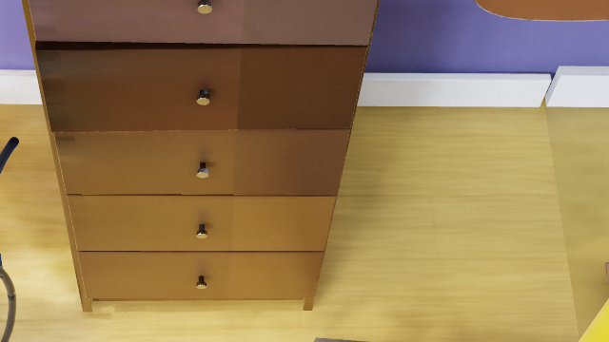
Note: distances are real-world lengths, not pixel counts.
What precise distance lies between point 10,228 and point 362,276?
58.4 centimetres

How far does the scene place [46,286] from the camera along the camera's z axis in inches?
81.45

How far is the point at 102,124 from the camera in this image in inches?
58.61

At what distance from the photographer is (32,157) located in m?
2.178

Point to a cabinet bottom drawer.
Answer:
[258, 272]

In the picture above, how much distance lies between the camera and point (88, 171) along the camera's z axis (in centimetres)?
160.6

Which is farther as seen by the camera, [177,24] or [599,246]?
[599,246]

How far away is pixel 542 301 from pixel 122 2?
42.61 inches

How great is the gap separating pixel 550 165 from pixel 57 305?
0.878 metres

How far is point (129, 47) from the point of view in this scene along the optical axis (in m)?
1.359

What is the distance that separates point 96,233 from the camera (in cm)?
176.3

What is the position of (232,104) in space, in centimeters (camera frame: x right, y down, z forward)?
(-8.2, -7.6, 146.8)

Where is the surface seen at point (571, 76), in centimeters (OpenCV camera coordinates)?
(46.1, -16.4, 221.6)

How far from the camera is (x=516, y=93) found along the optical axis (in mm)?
2257

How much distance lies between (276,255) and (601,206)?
26.27 inches

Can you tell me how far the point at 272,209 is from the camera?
5.637ft

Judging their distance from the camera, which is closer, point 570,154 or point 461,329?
point 461,329

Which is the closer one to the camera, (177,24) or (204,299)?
(177,24)
